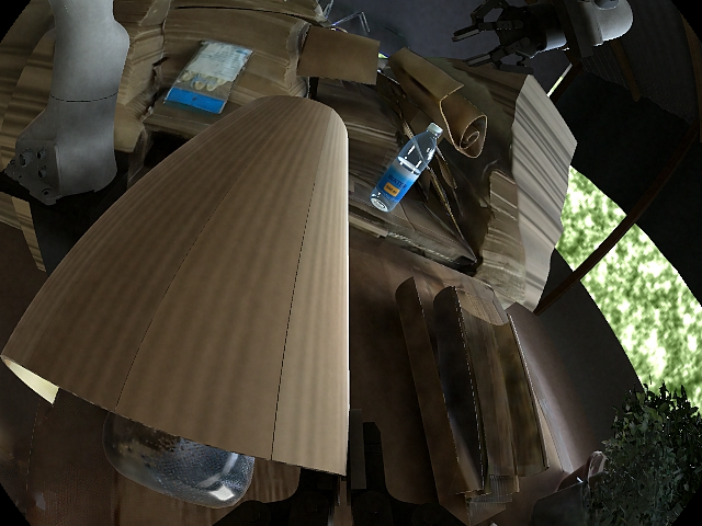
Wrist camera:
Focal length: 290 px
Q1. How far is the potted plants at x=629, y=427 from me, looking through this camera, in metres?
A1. approximately 0.343 m

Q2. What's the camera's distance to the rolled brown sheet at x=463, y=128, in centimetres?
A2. approximately 56.9 cm

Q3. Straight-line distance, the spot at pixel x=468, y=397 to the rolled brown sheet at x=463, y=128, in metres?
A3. approximately 0.552 m

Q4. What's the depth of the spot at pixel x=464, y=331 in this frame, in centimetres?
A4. approximately 43.6 cm

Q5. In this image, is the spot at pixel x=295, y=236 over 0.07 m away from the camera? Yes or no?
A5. yes

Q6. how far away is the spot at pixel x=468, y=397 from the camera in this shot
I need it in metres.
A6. approximately 0.329 m

